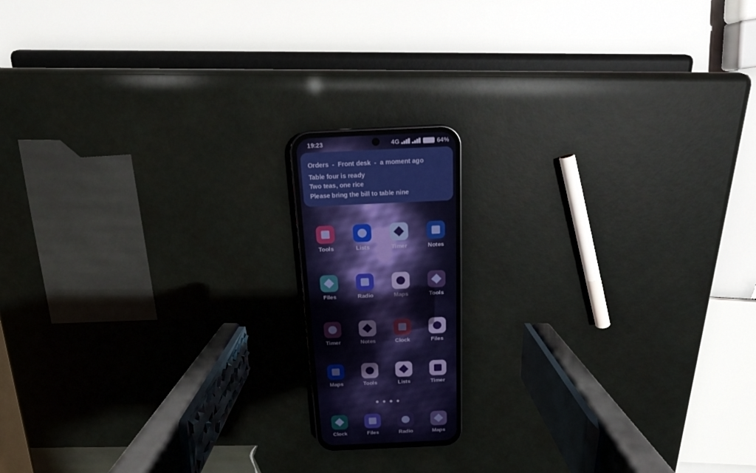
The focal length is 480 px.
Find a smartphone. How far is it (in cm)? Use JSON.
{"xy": [396, 216], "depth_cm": 21.9}
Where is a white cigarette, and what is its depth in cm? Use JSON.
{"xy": [568, 165], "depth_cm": 21.6}
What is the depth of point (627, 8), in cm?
24.4
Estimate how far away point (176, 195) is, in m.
0.23
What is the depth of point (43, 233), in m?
0.23
